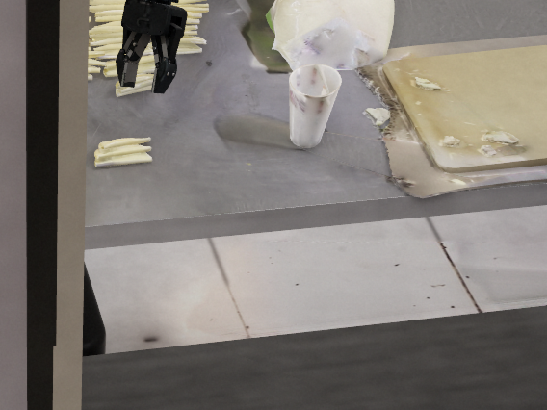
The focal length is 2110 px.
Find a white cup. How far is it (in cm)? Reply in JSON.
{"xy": [322, 79], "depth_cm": 315.7}
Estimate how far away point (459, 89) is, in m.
3.289
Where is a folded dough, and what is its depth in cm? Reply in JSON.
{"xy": [112, 153], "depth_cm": 308.7}
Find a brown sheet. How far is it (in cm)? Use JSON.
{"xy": [414, 165], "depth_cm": 312.4}
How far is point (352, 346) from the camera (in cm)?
396.6
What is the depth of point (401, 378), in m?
3.895
